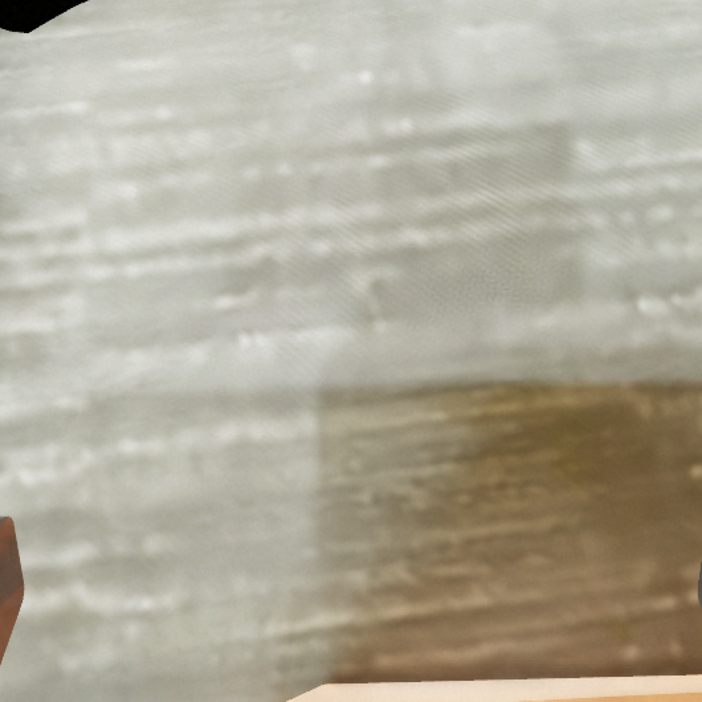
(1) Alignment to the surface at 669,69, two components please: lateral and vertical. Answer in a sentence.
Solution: For a straight-on approach to the surface at 669,69, shift the end effector 14.8 centimeters to the right and 4.2 centimeters up.
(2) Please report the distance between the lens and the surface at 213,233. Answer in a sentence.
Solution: From where the picture was taken, the surface at 213,233 is about 38.2 centimeters away.
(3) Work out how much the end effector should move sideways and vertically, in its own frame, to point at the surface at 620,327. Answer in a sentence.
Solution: The alignment correction needed for the surface at 620,327 in the tool frame is 10.8 centimeters to the right and 6.0 centimeters down.
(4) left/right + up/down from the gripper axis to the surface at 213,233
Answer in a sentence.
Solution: The sideways and vertical offset from the gripper's axis to the surface at 213,233 is 7.4 centimeters to the left and 2.6 centimeters down.
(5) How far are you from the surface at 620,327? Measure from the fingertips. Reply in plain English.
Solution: Straight-line range from the fingertips to the surface at 620,327: 26.5 centimeters.
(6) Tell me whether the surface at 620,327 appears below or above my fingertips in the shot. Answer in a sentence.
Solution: The surface at 620,327 appears above the fingertips in the shot.
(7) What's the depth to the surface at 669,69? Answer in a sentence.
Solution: The depth of the surface at 669,69 is 41.7 centimeters.
